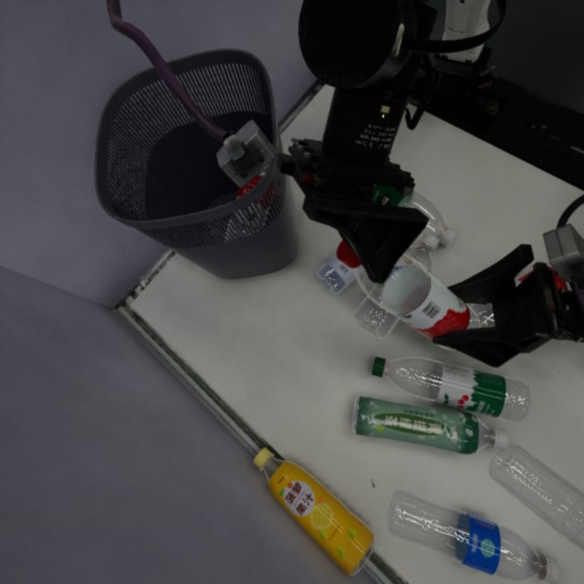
point (56, 20) depth estimate ... 451 mm
the yellow plastic bottle at pixel (293, 488) depth estimate ... 553 mm
the grey bin at pixel (182, 161) depth estimate ... 670 mm
the clear plastic bottle at pixel (496, 398) depth estimate ... 532 mm
the green plastic bottle at pixel (373, 421) depth estimate ... 559 mm
point (336, 364) depth estimate ... 651 mm
point (507, 78) camera range ... 740 mm
nearer item, point (256, 576) vs point (212, 188) ... Point (256, 576)
